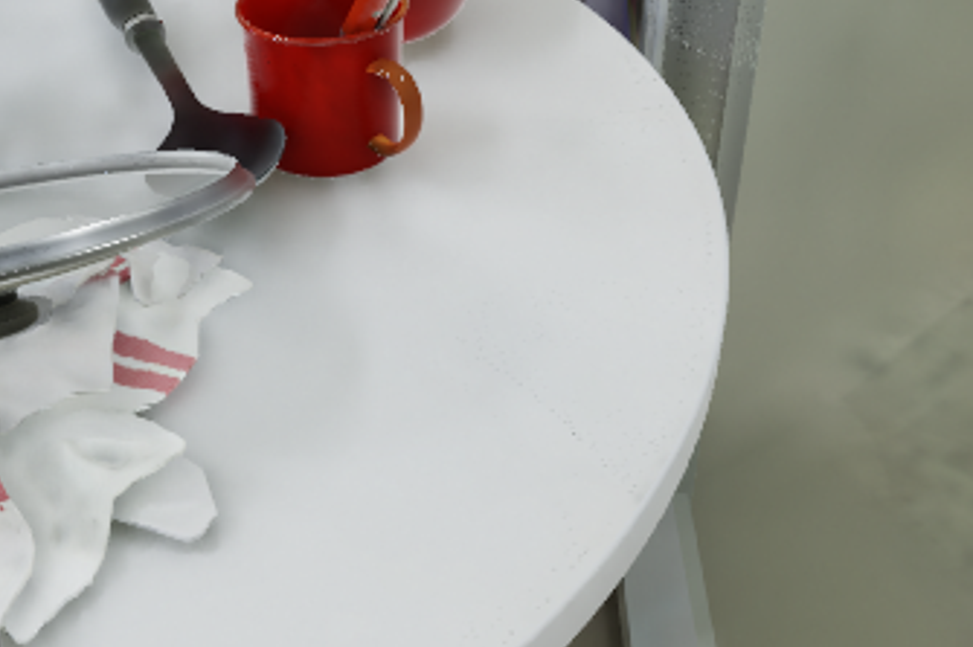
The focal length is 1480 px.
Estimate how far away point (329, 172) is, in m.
0.753
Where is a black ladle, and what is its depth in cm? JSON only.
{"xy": [245, 129], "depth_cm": 76.4}
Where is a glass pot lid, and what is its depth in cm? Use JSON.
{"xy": [39, 233], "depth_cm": 69.4}
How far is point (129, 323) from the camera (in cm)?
64.9
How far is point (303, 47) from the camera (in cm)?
71.6
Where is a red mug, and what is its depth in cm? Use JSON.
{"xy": [323, 100], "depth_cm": 73.0}
